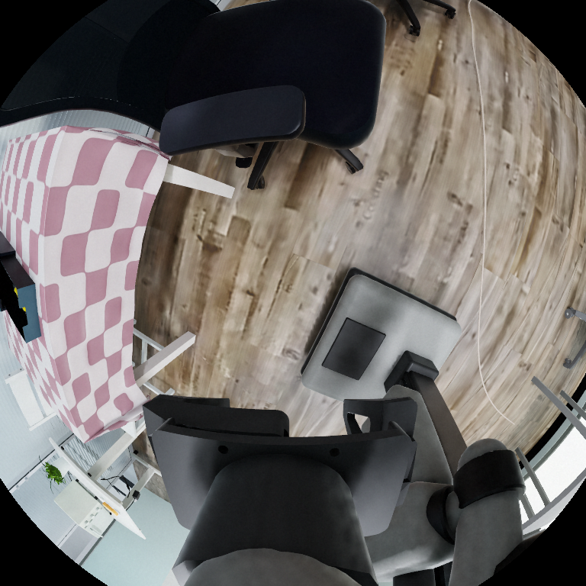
Point (217, 305) closer than point (251, 418)?
Options: Yes | No
No

Point (183, 303) closer than point (252, 187)?
Options: Yes | No
No

The white chair at (50, 412) closer than point (285, 111)?
Options: No | Yes
No

Estimate the true distance between point (183, 303) and the white chair at (50, 412).
Options: 151.9 in | 76.6 in | 301.2 in | 38.6 in
38.6 in

How far is point (552, 236) from where the picture was taken?
Options: 26.0 in | 56.0 in
26.0 in

What is the depth value of point (197, 265)?
Options: 20.8 in | 10.7 in | 40.5 in
40.5 in

